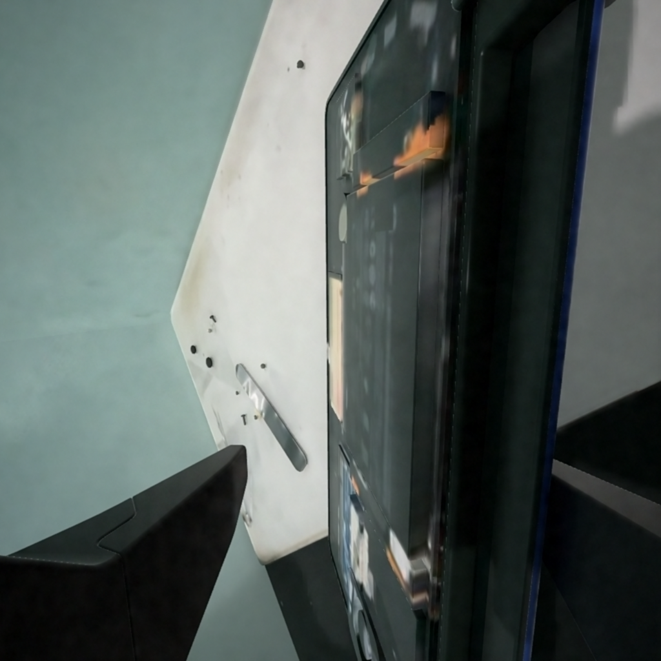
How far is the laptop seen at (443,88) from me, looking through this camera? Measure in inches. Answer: I'd say 3.6 inches.
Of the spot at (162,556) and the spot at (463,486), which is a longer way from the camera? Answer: The spot at (463,486) is deeper.
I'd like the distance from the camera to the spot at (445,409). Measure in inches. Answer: About 3.8 inches.
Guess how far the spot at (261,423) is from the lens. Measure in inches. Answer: Estimated at 13.8 inches.
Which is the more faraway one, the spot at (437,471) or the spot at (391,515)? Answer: That would be the spot at (391,515).
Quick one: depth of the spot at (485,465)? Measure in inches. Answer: Roughly 3.8 inches.
